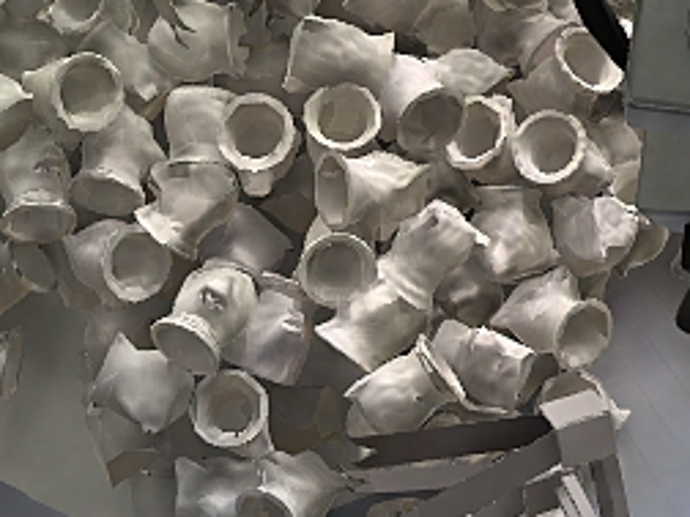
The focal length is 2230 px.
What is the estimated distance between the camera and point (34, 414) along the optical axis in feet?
2.55

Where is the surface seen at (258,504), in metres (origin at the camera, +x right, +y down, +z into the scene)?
(-0.028, 0.079, 0.723)

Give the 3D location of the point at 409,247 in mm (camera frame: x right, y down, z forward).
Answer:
(20, -3, 703)

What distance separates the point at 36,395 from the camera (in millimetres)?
776

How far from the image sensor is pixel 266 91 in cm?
73.0

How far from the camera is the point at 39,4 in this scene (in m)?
0.74

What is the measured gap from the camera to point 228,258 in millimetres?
720

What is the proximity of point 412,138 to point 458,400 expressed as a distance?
0.280ft

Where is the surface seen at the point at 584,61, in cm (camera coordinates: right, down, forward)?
(7.8, -6.4, 72.3)

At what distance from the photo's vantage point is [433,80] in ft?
2.32

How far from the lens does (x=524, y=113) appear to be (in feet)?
2.40

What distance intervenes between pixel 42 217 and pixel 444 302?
13.6cm

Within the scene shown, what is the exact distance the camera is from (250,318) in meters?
0.72

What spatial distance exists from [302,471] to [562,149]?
135mm

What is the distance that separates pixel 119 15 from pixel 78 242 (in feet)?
0.25

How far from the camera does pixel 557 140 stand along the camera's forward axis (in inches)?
28.55
